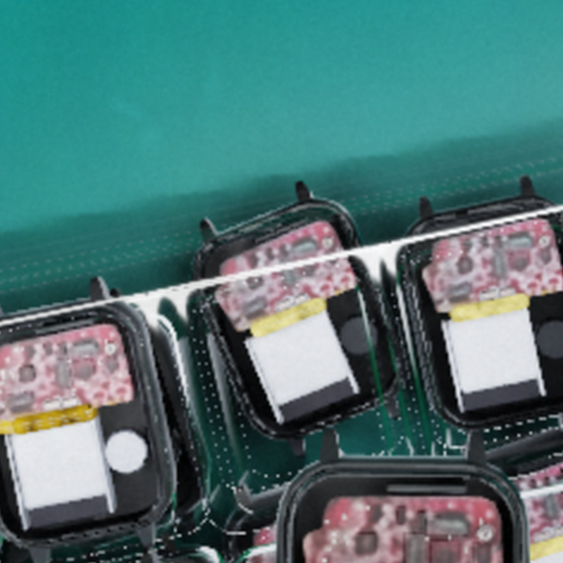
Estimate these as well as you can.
The surface at (151, 87) and the surface at (22, 356) are seven centimetres apart.
The surface at (473, 32) sits twenty-three centimetres from the camera.
Measured point to point, the surface at (473, 32) and the surface at (418, 91) are two centimetres apart.
In camera coordinates, the surface at (91, 332) has a depth of twenty-two centimetres.
From the lens, the surface at (151, 87) is about twenty-four centimetres away.
The surface at (22, 356) is at a depth of twenty-two centimetres.
The distance from the camera to the surface at (495, 106) is twenty-four centimetres.
A straight line from the surface at (91, 332) to the surface at (495, 106) would be ten centimetres long.
